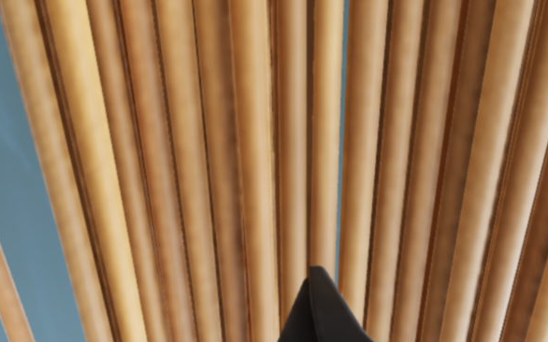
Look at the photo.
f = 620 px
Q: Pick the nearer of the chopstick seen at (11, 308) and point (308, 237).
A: point (308, 237)
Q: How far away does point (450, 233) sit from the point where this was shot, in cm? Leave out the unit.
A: 16
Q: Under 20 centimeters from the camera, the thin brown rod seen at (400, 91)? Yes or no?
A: yes
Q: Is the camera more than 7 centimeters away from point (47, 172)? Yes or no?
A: yes
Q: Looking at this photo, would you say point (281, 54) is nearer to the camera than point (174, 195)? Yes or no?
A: yes
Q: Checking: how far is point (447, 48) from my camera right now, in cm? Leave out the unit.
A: 13
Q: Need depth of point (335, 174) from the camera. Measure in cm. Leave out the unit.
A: 15
